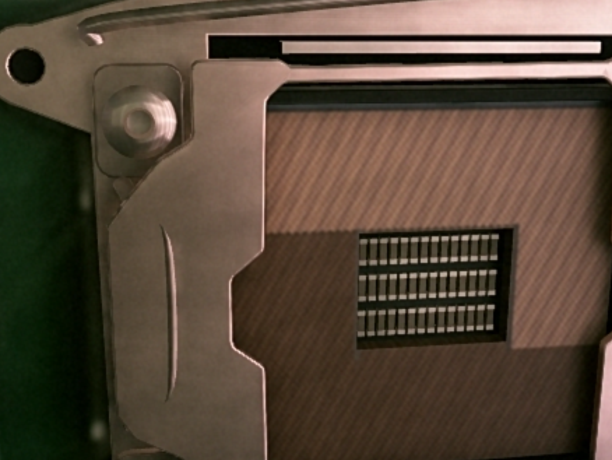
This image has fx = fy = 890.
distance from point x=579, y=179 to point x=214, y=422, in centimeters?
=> 5.3 cm.
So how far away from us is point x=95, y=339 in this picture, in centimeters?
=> 10.8 cm.
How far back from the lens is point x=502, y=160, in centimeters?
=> 10.8 cm.
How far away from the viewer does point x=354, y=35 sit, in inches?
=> 4.1 in.
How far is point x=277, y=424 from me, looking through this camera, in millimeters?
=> 111 mm.
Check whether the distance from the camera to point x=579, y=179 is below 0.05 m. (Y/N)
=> N.
